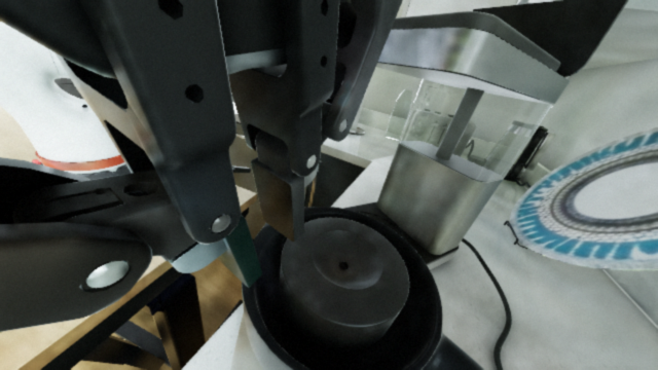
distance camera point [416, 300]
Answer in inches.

5.9 inches

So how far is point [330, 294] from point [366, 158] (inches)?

30.5 inches

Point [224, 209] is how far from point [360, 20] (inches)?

2.7 inches

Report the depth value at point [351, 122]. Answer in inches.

3.1 inches

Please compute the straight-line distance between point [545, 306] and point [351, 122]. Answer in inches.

20.9 inches

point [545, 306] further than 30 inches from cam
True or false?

false

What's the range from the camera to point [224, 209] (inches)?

1.8 inches

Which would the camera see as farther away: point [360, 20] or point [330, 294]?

point [330, 294]

